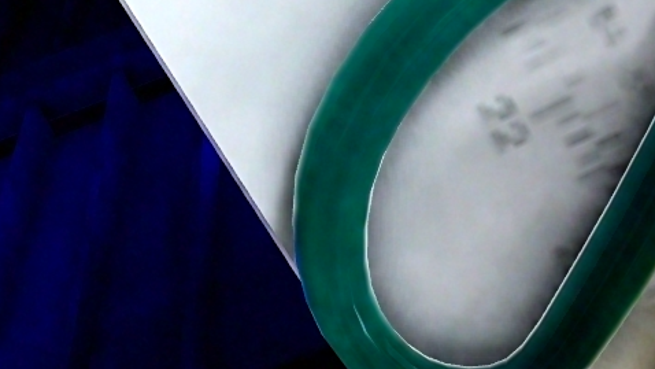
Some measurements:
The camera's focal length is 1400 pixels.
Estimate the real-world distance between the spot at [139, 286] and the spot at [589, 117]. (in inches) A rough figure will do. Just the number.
13
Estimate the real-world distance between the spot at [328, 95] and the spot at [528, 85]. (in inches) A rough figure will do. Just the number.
1
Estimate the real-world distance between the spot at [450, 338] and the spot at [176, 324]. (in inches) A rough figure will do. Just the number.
11
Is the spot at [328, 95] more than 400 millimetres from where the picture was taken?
No.
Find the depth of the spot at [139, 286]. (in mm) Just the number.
511
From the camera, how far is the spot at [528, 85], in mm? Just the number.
189
